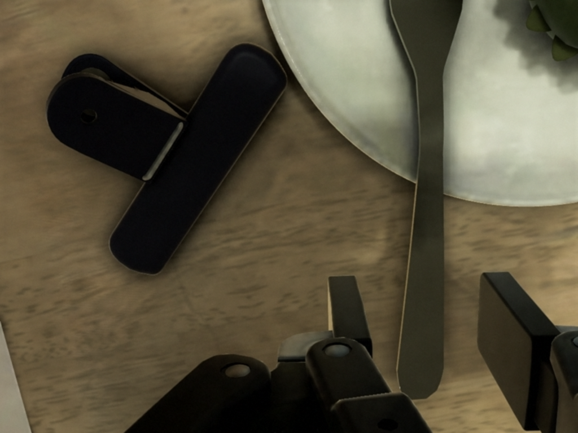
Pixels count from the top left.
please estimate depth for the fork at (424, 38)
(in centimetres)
20.1 cm.

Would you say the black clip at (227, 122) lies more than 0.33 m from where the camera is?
No.

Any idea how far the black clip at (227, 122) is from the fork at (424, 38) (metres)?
0.066 m.

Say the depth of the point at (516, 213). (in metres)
0.231 m.

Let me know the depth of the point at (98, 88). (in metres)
0.191 m.

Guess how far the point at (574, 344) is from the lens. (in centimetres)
12.2 cm.

